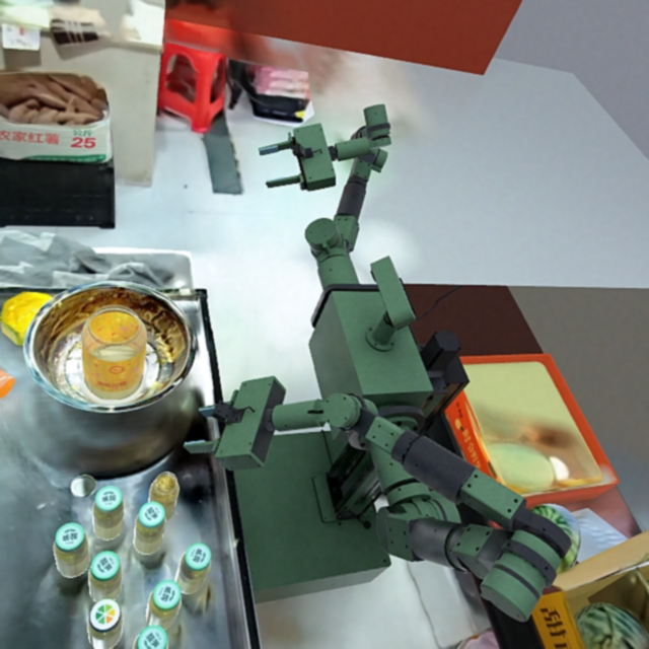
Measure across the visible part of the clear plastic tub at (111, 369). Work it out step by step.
True size: about 14.0 cm
Edges: (82, 352), (145, 352)
Apparent size = 145 - 82 = 63 px
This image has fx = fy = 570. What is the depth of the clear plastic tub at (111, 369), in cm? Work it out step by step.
Distance = focal length * true size / apparent size = 570 * 14.0 / 63 = 126.7 cm
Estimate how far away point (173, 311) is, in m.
1.54
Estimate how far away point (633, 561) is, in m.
1.34
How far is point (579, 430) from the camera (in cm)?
173.5
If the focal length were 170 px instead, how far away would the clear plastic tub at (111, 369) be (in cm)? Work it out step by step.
Distance = focal length * true size / apparent size = 170 * 14.0 / 63 = 37.8 cm
